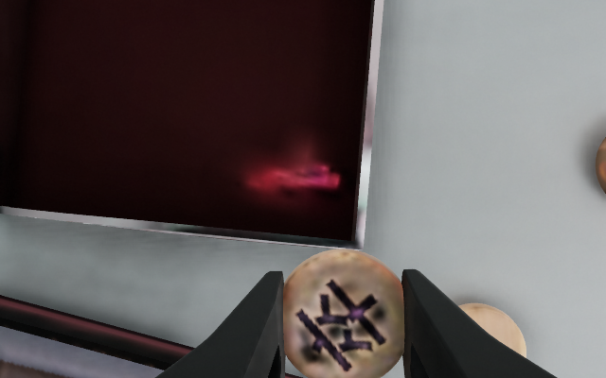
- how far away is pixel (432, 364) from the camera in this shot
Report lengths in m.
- approximately 0.09 m
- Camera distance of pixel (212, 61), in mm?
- approximately 181 mm
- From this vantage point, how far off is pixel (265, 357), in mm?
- approximately 88 mm
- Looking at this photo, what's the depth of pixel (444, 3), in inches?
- approximately 7 in
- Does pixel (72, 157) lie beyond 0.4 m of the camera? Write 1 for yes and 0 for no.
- 0
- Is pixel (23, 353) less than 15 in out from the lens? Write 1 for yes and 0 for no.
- 1
